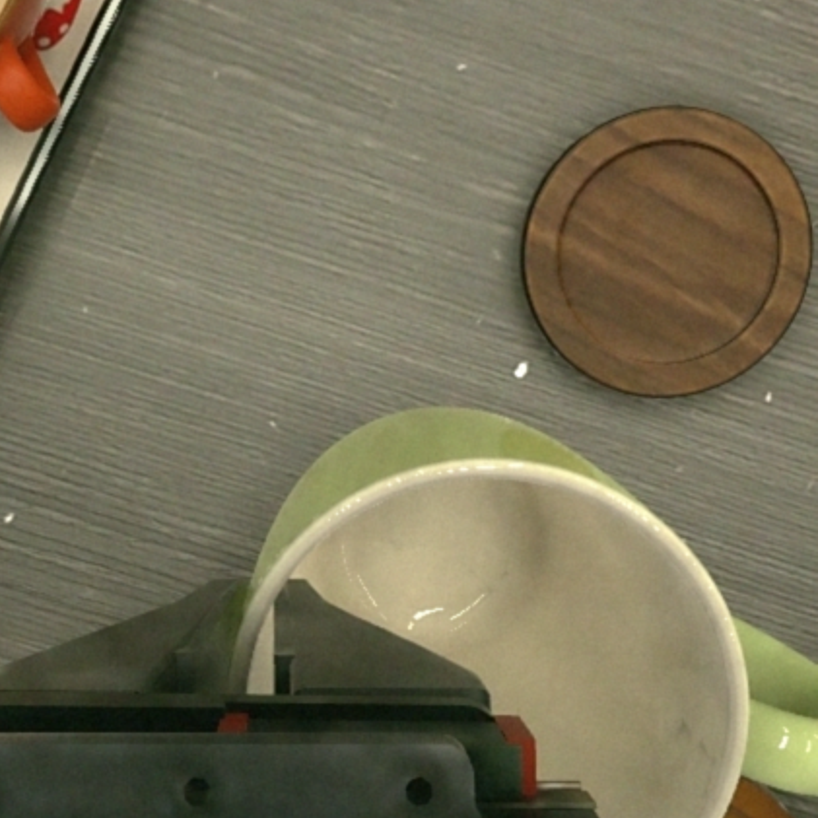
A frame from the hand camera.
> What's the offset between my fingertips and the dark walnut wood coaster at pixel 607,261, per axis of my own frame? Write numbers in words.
Four inches right, then four inches up, then four inches forward
